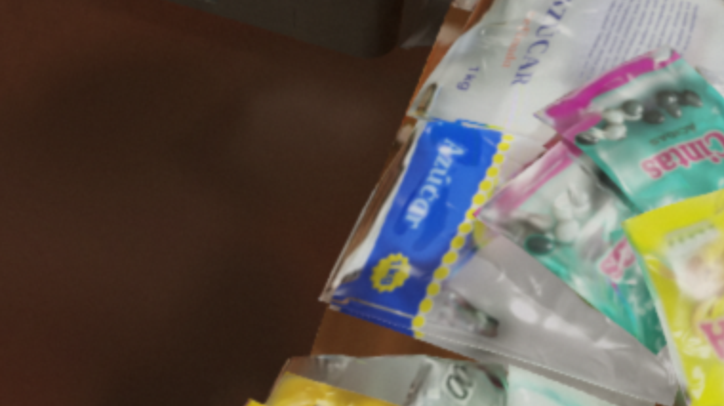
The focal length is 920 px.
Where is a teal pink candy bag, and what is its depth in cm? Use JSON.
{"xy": [545, 223], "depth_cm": 56.4}
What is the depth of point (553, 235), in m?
0.561
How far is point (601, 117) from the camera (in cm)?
57.6
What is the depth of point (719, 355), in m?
0.525
